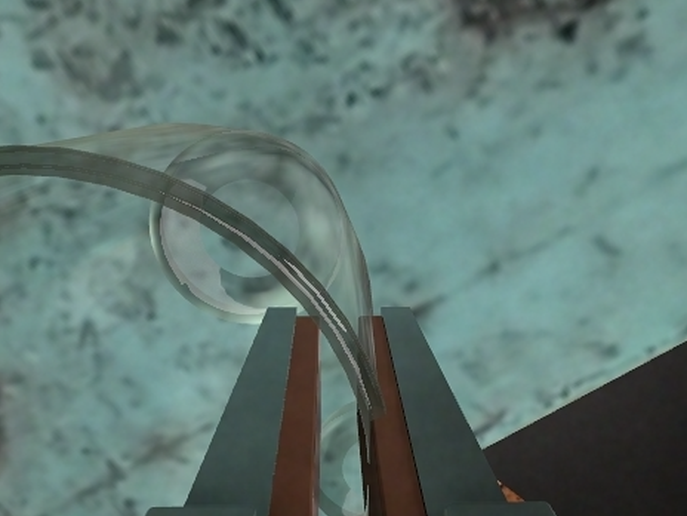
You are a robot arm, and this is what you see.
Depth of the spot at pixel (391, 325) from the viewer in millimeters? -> 77 mm.
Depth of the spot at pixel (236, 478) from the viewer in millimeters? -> 47 mm.
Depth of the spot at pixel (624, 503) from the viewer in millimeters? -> 530 mm.
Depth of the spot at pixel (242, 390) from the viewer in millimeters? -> 61 mm.
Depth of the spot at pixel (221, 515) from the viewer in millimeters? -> 36 mm.
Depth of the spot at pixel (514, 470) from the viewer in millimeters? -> 524 mm.
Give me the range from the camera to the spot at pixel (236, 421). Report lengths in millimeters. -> 55 mm.
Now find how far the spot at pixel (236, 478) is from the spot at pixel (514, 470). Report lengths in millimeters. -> 525 mm.
